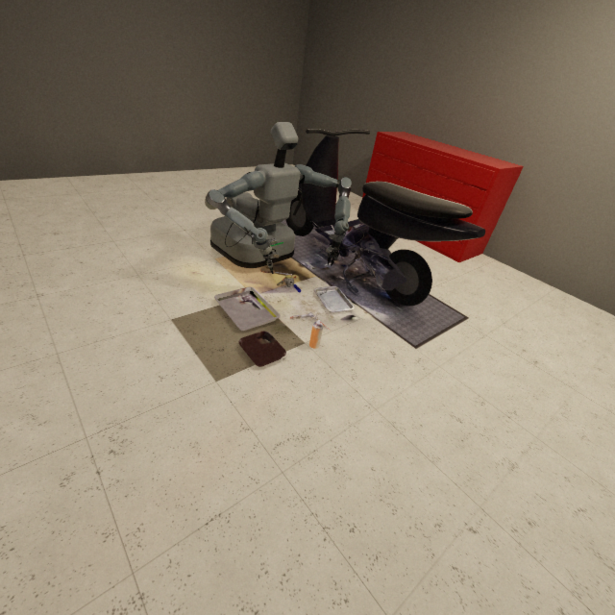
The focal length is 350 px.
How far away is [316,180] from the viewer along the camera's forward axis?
2603mm

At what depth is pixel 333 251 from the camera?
100.48 inches

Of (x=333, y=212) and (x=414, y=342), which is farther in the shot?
(x=333, y=212)

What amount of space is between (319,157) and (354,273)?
981 mm

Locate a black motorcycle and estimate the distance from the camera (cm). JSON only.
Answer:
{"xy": [426, 214], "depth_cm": 219.1}

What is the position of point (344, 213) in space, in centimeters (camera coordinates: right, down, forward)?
(26.5, -67.1, 251.0)

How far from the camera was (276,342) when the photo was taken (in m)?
2.09

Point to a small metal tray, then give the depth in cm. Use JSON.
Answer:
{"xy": [335, 298], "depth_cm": 264.0}

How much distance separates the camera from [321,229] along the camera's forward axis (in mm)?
2868

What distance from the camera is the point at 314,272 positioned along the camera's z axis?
9.582 ft

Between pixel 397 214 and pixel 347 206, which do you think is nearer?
pixel 397 214

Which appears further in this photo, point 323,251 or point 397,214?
point 323,251

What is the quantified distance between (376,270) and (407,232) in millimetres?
354

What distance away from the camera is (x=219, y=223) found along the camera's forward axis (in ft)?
9.33

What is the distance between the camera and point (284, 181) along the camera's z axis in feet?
8.03

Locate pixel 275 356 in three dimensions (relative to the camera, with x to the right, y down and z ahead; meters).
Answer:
(-0.186, 0.280, 2.023)

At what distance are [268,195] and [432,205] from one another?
1.09m

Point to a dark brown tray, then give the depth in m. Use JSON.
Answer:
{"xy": [258, 347], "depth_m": 2.064}

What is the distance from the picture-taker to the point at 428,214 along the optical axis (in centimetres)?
218.3

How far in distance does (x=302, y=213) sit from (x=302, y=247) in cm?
32.7

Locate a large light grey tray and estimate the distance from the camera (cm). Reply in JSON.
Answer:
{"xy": [239, 304], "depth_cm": 241.5}
